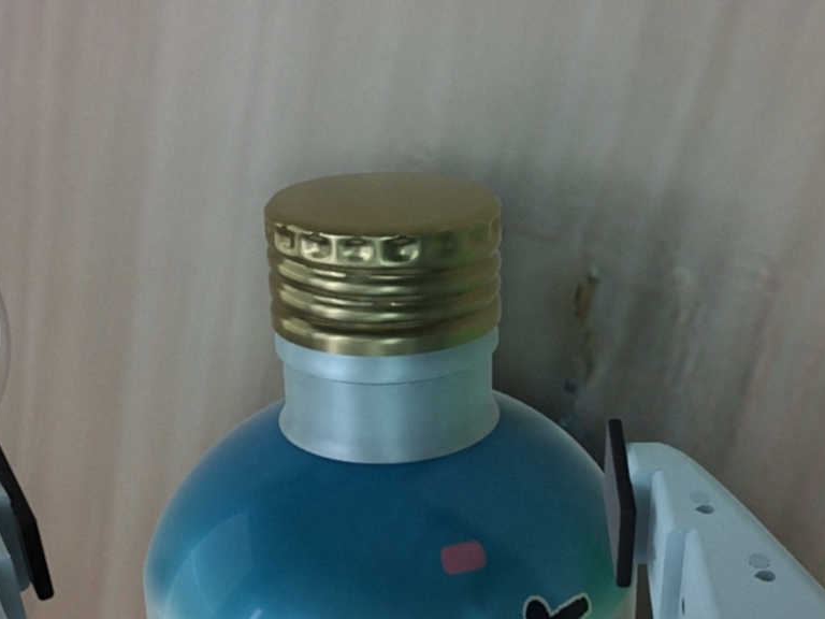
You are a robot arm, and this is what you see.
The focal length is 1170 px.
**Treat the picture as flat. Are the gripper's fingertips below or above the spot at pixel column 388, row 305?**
below

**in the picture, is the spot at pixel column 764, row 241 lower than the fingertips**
no

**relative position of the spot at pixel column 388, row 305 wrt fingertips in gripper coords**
9 millimeters to the left / 9 millimeters up / 15 millimeters forward

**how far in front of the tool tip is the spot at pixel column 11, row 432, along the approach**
approximately 77 millimeters

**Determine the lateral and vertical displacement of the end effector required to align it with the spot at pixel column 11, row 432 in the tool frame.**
86 millimeters to the left / 52 millimeters down

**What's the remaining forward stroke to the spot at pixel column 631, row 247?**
approximately 51 millimeters

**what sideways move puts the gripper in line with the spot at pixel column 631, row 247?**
23 millimeters to the right

